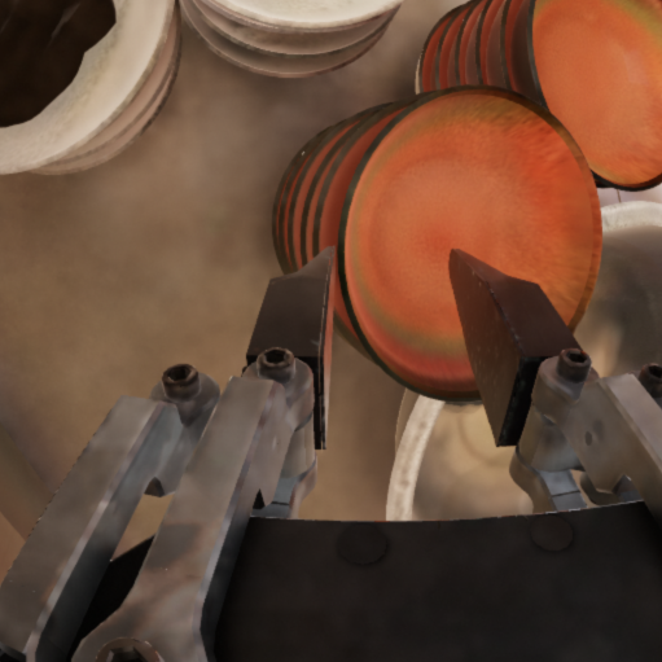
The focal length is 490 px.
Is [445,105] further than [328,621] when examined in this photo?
Yes

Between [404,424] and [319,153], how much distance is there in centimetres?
18.9

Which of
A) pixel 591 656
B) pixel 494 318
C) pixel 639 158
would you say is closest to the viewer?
pixel 591 656

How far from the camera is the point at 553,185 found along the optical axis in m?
0.194

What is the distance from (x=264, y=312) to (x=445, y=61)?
0.832ft

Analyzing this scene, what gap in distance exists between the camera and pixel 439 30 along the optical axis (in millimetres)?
258

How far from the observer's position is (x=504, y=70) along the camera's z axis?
0.179 metres

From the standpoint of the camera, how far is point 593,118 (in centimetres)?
21.4

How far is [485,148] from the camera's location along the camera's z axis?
194 millimetres

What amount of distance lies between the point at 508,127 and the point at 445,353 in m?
0.100

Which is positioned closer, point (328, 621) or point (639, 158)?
point (328, 621)

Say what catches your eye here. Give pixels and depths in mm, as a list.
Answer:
- dark brown cloth [71,5]: 154 mm

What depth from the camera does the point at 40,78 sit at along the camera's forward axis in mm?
162

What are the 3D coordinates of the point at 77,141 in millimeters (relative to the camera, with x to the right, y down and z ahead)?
(-100, -72, 162)

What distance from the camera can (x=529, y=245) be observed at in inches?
8.41

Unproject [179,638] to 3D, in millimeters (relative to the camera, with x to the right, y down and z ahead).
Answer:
(-11, 22, 30)

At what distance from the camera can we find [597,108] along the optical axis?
0.213 meters
